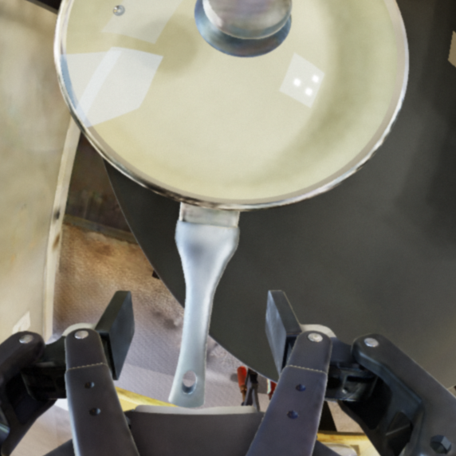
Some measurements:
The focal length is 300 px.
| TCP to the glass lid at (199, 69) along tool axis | 0.055 meters. |
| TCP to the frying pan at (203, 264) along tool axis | 0.089 meters. |
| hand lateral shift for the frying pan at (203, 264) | 0.003 meters to the right. |
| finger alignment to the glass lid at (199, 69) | 0.000 meters to the right and 0.125 meters up. |
